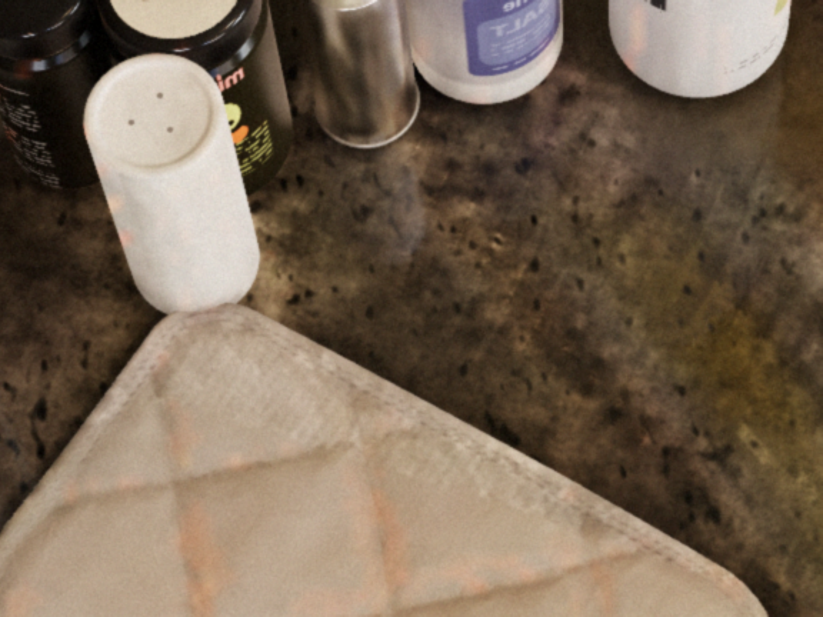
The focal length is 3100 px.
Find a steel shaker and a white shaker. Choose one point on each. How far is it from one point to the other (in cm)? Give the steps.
Steel shaker: at (367, 33), depth ~ 82.8 cm
White shaker: at (170, 134), depth ~ 79.4 cm
Gap in the image plane ~ 5.9 cm
Depth gap = 82.8 - 79.4 = 3.4 cm
Distance = sqrt(gap in the image plane**2 + depth gap**2) = sqrt(5.9**2 + 3.4**2) = 6.8 cm
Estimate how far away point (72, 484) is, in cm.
84.7
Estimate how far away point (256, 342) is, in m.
0.858
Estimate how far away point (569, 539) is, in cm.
82.6
